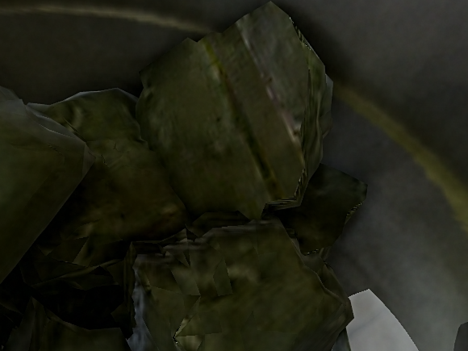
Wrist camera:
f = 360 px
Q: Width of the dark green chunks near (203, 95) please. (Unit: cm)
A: 4.8 centimeters
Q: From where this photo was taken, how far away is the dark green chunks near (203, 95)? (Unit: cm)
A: 9.2 centimeters
